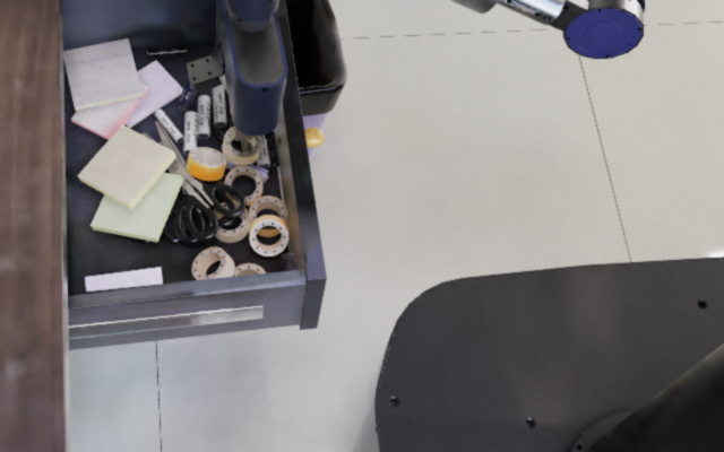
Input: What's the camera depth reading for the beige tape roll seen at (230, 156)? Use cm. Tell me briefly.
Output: 111.8 centimetres.
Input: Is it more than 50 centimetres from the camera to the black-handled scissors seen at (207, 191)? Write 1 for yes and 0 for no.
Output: 1
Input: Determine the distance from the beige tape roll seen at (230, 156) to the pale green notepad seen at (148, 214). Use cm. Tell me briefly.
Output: roughly 10.7 centimetres
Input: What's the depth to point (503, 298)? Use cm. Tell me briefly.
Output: Approximately 128.4 centimetres.
